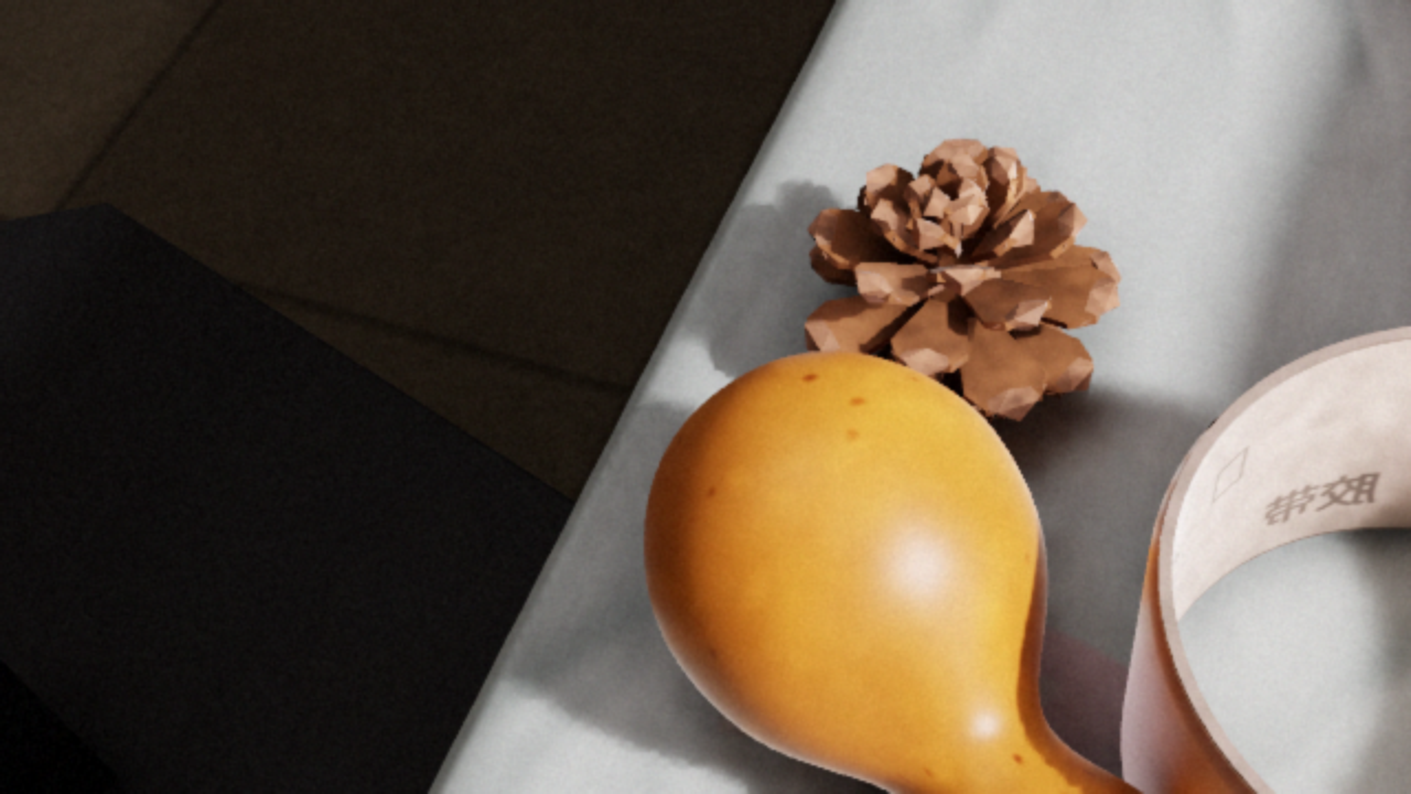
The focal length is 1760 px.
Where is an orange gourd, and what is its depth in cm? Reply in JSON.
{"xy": [869, 578], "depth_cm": 21.1}
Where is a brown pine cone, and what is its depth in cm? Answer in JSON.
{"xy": [918, 261], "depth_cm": 26.9}
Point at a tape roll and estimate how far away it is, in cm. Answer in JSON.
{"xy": [1235, 486], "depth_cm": 23.4}
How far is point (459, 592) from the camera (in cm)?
83.1
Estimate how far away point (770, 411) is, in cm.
22.2
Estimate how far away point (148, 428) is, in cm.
91.0
